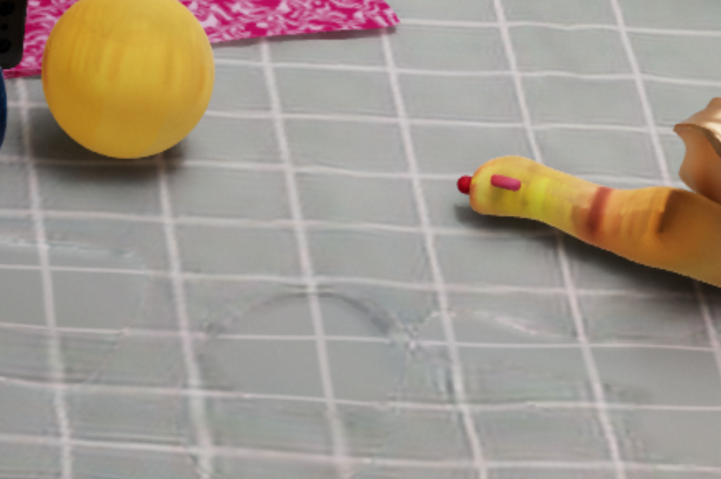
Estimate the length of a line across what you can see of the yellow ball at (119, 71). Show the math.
Actual size ≈ 6.3 cm
Edges: (41, 71), (214, 71)
Size in the image = 214 − 41 = 173 px
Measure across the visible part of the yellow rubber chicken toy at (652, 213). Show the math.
Actual size ≈ 2.8 cm
Edges: (639, 262), (661, 186)
Size in the image = √((661 − 639)² + (262 − 186)²) = 79 px
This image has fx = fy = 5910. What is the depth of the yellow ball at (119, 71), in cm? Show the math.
Distance = focal length × actual size ÷ size in the image = 5910 × 6.3 ÷ 173 = 215.2 cm
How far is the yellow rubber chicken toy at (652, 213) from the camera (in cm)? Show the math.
Distance = focal length × actual size ÷ size in the image = 5910 × 2.8 ÷ 79 = 209.5 cm
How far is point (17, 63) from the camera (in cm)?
217.8
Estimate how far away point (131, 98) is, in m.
2.118
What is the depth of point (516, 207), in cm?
213.2
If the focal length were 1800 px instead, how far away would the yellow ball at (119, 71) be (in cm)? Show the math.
Distance = focal length × actual size ÷ size in the image = 1800 × 6.3 ÷ 173 = 65.5 cm
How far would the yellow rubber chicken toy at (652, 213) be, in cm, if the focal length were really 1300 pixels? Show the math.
Distance = focal length × actual size ÷ size in the image = 1300 × 2.8 ÷ 79 = 46.1 cm
